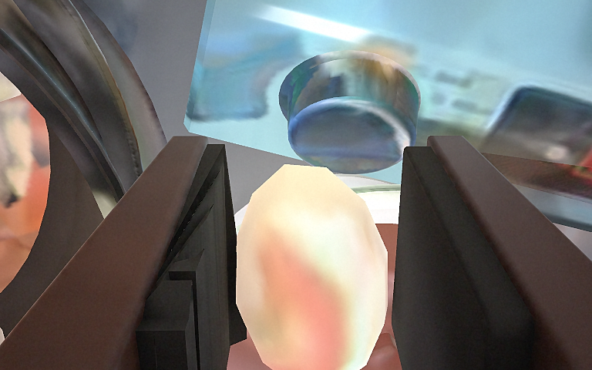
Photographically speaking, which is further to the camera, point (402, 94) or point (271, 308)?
point (402, 94)

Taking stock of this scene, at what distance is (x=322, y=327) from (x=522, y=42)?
139mm

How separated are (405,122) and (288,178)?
4.48 inches

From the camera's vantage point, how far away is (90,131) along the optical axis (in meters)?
0.117

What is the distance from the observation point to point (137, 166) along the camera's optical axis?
0.536 feet

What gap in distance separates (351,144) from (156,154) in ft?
0.195

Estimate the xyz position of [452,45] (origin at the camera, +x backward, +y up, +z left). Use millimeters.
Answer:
(-180, 40, -45)

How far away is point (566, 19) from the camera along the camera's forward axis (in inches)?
7.03

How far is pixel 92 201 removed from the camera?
19.7 cm

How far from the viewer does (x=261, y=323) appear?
0.072 metres

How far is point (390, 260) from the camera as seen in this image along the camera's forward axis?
22.6 cm

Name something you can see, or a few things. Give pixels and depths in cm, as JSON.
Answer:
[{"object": "small egg", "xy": [296, 319], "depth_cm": 7.1}]

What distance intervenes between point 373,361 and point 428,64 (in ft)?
0.351

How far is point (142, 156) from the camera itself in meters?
0.174

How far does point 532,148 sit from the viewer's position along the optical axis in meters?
0.210

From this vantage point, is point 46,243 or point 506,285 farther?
point 46,243

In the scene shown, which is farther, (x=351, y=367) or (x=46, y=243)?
(x=46, y=243)

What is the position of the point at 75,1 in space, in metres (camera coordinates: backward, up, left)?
(-0.157, 0.046, 0.056)
